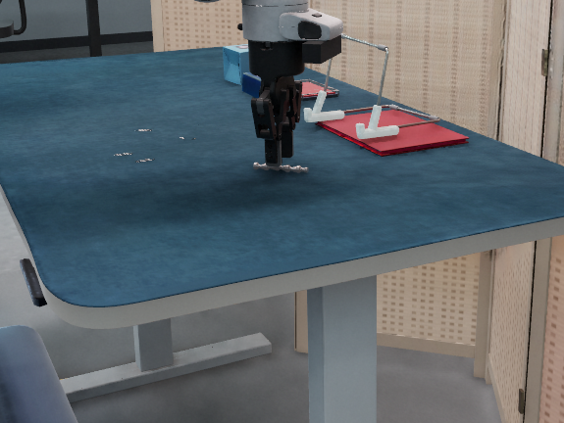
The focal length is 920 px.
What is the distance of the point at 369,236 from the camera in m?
1.031

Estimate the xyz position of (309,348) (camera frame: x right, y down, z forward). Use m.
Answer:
(0.038, 0.182, 1.241)

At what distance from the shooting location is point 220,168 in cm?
129.9

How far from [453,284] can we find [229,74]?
0.738 meters

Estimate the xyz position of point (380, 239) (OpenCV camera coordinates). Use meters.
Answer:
(0.110, 0.031, 1.021)

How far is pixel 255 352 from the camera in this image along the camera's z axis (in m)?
2.343

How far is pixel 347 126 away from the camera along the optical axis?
4.820 ft

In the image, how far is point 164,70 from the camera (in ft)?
6.674

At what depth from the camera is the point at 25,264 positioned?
1.083 metres

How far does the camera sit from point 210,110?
1.649 m

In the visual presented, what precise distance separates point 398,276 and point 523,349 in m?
0.540

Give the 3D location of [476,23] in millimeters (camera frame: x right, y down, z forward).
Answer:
(425, -411, 1957)

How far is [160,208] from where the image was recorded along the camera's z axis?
3.762 ft

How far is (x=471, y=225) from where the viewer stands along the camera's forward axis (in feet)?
3.452

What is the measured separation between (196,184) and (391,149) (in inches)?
11.70
